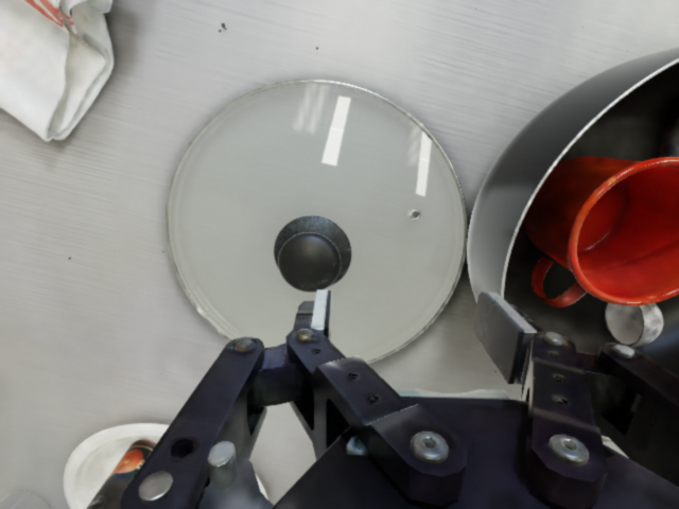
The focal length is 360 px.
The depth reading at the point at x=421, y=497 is 6.3 cm.
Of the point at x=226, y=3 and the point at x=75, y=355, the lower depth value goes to the point at x=226, y=3.
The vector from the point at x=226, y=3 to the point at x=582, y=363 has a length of 29.7 cm.
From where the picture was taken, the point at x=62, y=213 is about 31.2 cm away.
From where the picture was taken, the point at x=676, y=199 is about 23.6 cm away.
